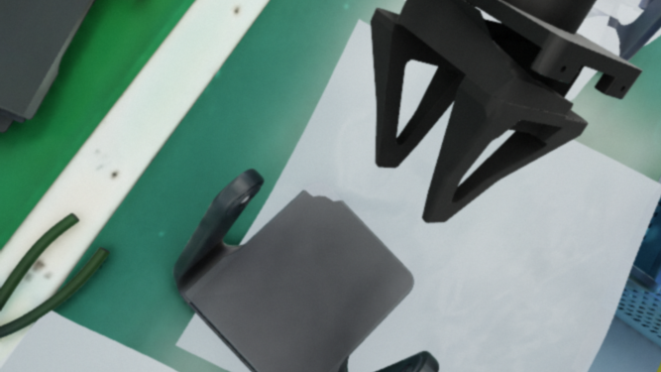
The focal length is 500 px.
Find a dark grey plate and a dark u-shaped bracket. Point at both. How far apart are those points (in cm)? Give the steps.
Dark grey plate: pixel (313, 251), depth ≈ 42.7 cm
Dark u-shaped bracket: pixel (205, 243), depth ≈ 35.4 cm
Offset across the image ≈ 6.8 cm
Depth offset = 42.7 - 35.4 = 7.3 cm
Distance = √(offset across the image² + depth offset²) = √(6.8² + 7.3²) = 10.0 cm
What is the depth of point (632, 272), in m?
0.81
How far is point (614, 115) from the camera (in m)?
0.50
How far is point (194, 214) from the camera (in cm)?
42.6
